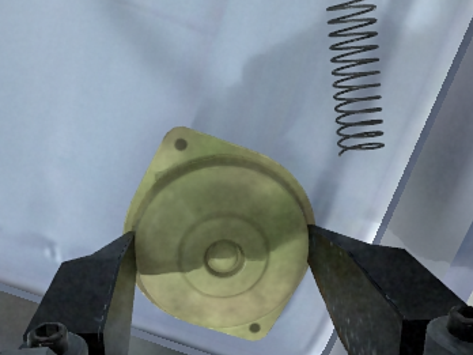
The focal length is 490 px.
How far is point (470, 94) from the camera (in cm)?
11.7
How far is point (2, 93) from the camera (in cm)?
14.7
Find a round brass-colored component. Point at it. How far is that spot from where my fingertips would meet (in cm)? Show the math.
Where the fingertips would meet: at (219, 237), depth ≈ 13.3 cm
Round brass-colored component: at (250, 227), depth ≈ 11.9 cm
Ahead = object depth − fingertip depth = 11.9 − 13.3 = -1.4 cm
Right of the fingertips ≈ 0.7 cm
Down from the fingertips ≈ -0.4 cm
Distance = √(ahead² + right² + down²) = √((-1.4)² + 0.7² + (-0.4)²) = 1.6 cm
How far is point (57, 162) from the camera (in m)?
0.15
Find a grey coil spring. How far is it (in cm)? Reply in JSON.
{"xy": [370, 6], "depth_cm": 11.6}
